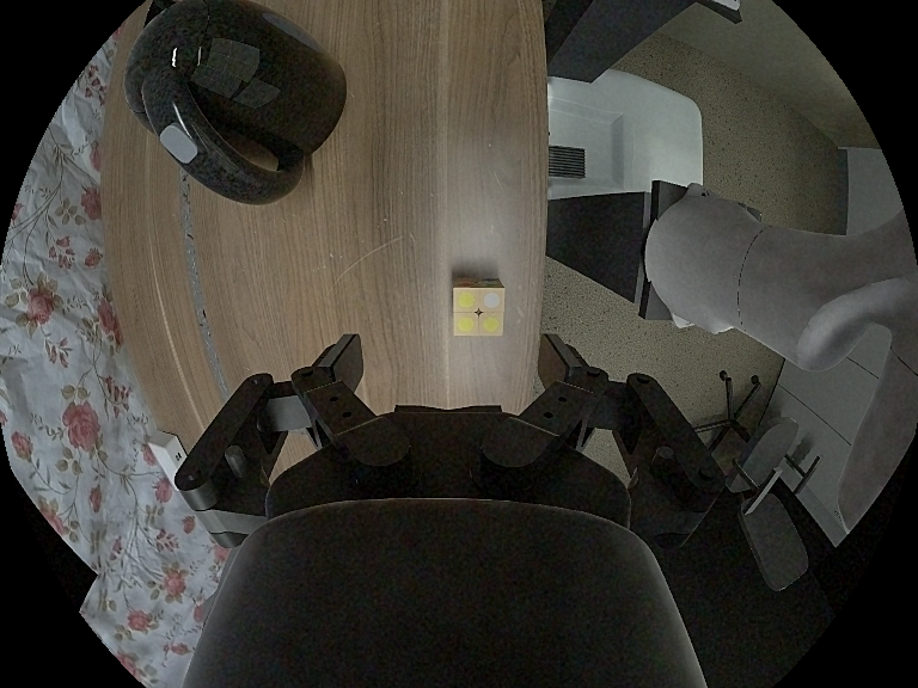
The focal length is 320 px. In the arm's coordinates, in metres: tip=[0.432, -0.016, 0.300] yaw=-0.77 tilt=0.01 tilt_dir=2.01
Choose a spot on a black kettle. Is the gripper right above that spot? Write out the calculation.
Black kettle: pixel (218, 94)
Where the gripper would land: (454, 272)
Gap right in the picture ≈ -0.158 m
Gap up in the picture ≈ 0.166 m
Picture right, in the arm's axes = (cos(yaw), sin(yaw)) = (cos(-0.77), sin(-0.77)) = (0.718, -0.696)
Picture up, in the arm's axes = (-sin(yaw), cos(yaw)) = (0.696, 0.718)
Move = gap right × picture right + gap up × picture up = -0.158 × (0.718, -0.696) + 0.166 × (0.696, 0.718) = (0.002, 0.229) m
New position = tip + move = (0.432, -0.016) + (0.002, 0.229) = (0.434, 0.213) m
Distance to move = √(0.002² + 0.229²) = 0.229 m
Lined up (within 0.02 m)? 0.229 ≥ 0.02, so no
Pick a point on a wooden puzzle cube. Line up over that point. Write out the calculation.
Wooden puzzle cube: pixel (479, 309)
Where the gripper would land: (454, 272)
Gap right in the picture ≈ 0.026 m
Gap up in the picture ≈ -0.028 m
Picture right, in the arm's axes = (cos(yaw), sin(yaw)) = (cos(-0.77), sin(-0.77)) = (0.718, -0.696)
Picture up, in the arm's axes = (-sin(yaw), cos(yaw)) = (0.696, 0.718)
Move = gap right × picture right + gap up × picture up = 0.026 × (0.718, -0.696) + (-0.028) × (0.696, 0.718) = (-0.001, -0.038) m
New position = tip + move = (0.432, -0.016) + (-0.001, -0.038) = (0.431, -0.054) m
Distance to move = √((-0.001)² + (-0.038)²) = 0.038 m
Already lined up (within 0.02 m)? 0.038 ≥ 0.02, so no
